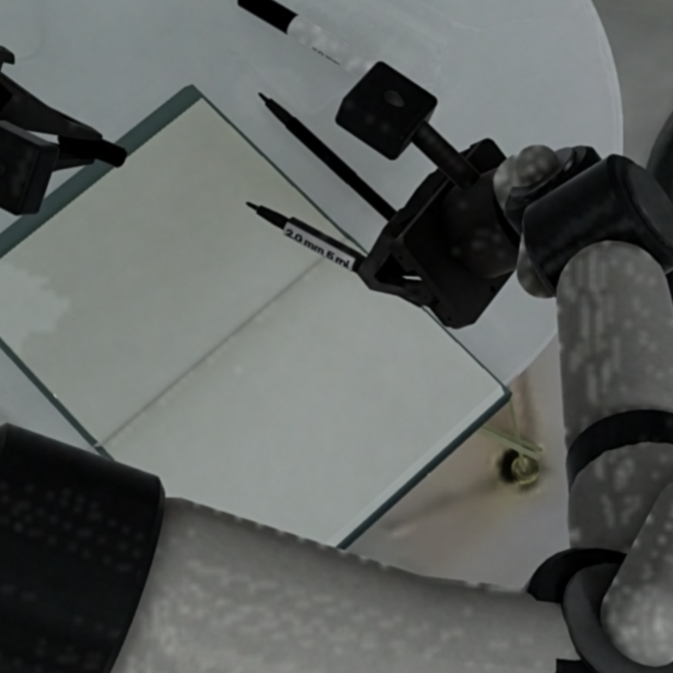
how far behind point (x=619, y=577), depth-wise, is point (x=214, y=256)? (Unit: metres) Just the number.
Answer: 0.54
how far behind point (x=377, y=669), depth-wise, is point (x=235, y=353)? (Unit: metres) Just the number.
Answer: 0.56
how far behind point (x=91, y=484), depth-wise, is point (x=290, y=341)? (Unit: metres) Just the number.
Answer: 0.58
